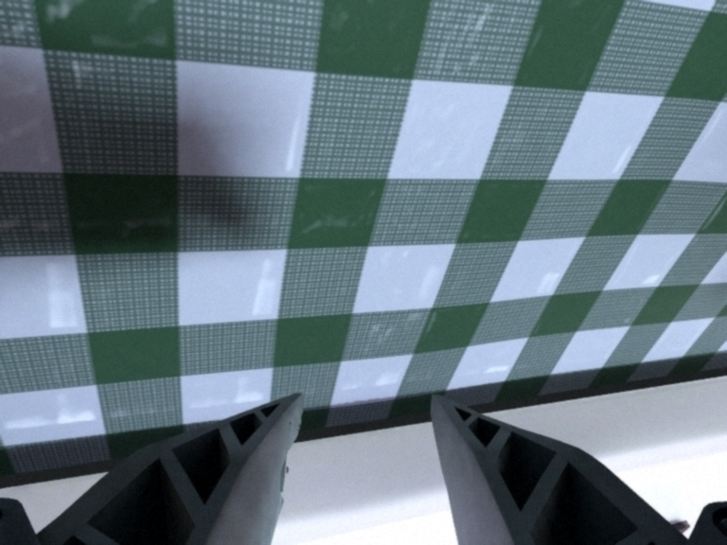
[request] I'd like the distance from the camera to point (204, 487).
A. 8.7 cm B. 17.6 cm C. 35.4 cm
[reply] A
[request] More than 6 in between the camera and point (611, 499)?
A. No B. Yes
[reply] A
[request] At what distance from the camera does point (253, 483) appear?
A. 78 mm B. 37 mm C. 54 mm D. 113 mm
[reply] A
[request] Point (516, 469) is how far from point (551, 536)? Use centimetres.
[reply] 1.6 cm.
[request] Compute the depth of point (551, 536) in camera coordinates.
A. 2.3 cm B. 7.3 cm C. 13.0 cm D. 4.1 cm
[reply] B
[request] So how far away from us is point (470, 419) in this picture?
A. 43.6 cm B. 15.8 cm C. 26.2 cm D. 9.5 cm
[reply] D
